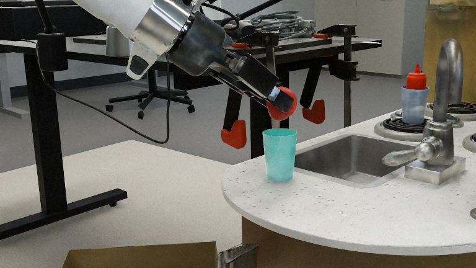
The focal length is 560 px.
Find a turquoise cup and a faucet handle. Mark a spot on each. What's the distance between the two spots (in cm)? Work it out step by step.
Turquoise cup: pixel (280, 171), depth ≈ 76.4 cm
Faucet handle: pixel (423, 149), depth ≈ 74.2 cm
Difference in the image plane ≈ 19.2 cm
Depth difference = 76.4 − 74.2 = 2.2 cm
Straight-line distance = √(difference in the image plane² + depth difference²) = √(19.2² + 2.2²) = 19.3 cm
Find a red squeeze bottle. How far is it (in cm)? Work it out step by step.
Position in the image: (416, 80)
Edges: (415, 89), (417, 64)
Size in pixels = √((417 − 415)² + (89 − 64)²) = 25 px
Actual size ≈ 4.6 cm
Depth = focal length × actual size ÷ size in pixels = 560 × 4.6 ÷ 25 = 103.0 cm
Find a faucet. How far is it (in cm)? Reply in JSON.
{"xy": [445, 80], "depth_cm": 75.4}
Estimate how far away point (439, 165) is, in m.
0.772
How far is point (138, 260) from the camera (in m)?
1.473
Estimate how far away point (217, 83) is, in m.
1.079
